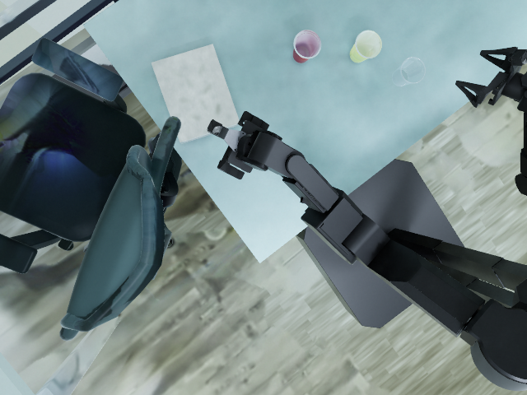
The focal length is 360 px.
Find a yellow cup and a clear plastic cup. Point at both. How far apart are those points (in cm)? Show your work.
Yellow cup: at (363, 49), depth ~ 103.6 cm
Clear plastic cup: at (403, 73), depth ~ 105.5 cm
Gap across the image ~ 14.0 cm
Depth gap = 105.5 - 103.6 = 1.9 cm
Distance = sqrt(gap across the image**2 + depth gap**2) = sqrt(14.0**2 + 1.9**2) = 14.1 cm
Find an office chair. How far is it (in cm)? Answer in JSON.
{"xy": [76, 164], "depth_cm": 123.2}
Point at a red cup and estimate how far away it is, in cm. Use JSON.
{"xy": [307, 51], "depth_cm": 101.7}
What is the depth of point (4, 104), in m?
1.21
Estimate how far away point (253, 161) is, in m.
0.71
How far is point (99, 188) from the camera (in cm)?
124.6
